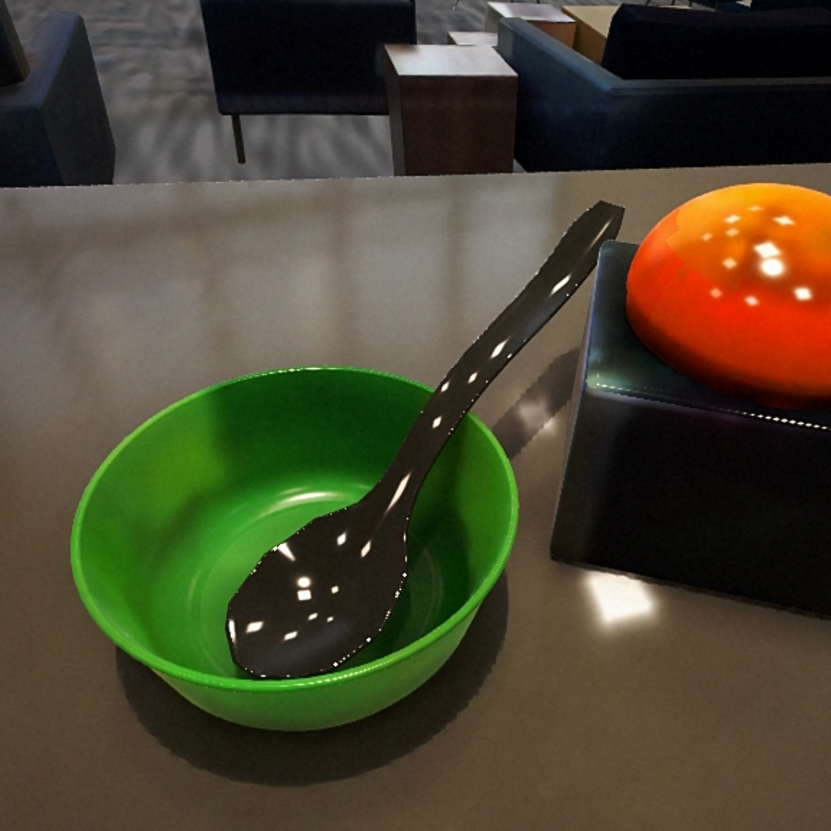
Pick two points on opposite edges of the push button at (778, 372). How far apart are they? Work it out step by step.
Real size ≈ 12.8 cm
Endpoints: (734, 595), (815, 190)
Size in the image = √((815 - 734)² + (595 - 190)²) = 413 px
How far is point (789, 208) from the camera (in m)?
0.194
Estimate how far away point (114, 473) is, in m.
0.201
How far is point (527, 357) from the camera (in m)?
0.338
